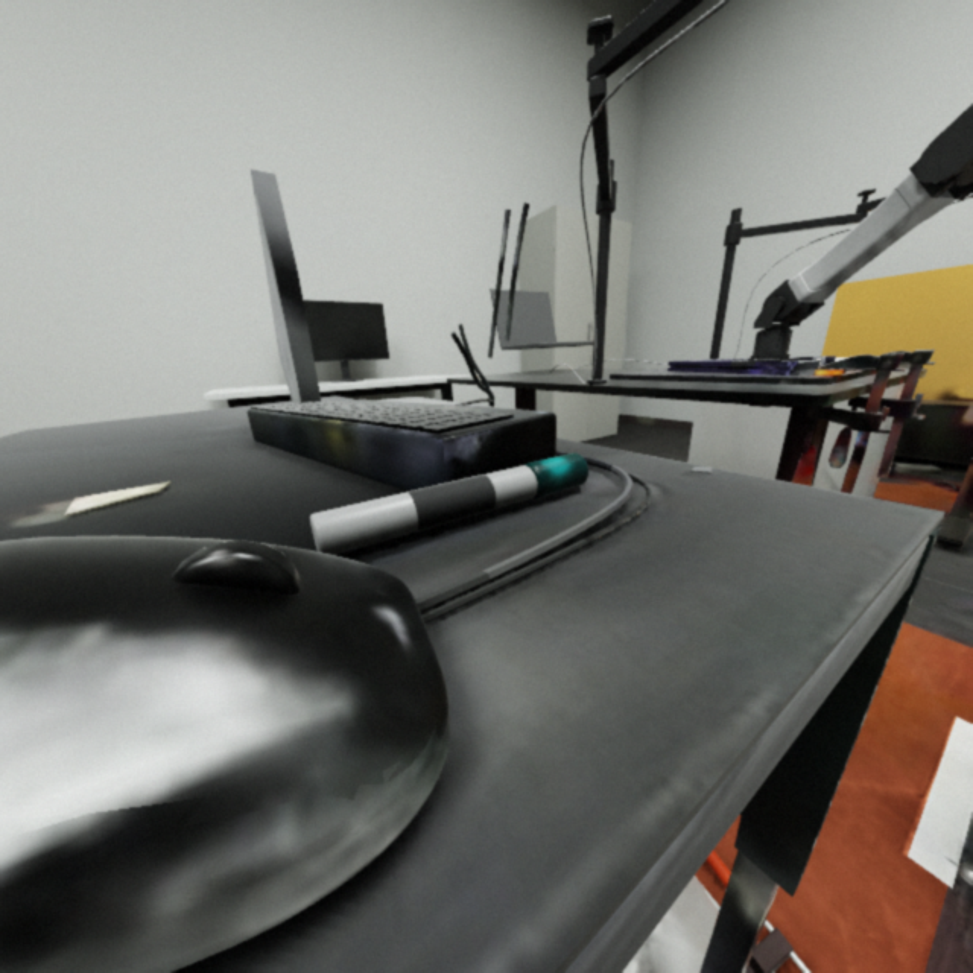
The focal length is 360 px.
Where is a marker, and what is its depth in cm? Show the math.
Position in the image: (447, 500)
Endpoints: (446, 483), (455, 521)
Apparent span = sqrt((455 - 446)**2 + (521 - 483)**2) = 39 px
True span ~ 1.6 cm
Distance from the camera = focal length * true span / apparent span = 360 * 1.6 / 39 = 14.8 cm
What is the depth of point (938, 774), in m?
0.705
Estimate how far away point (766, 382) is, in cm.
67.8
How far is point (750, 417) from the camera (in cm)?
153.8
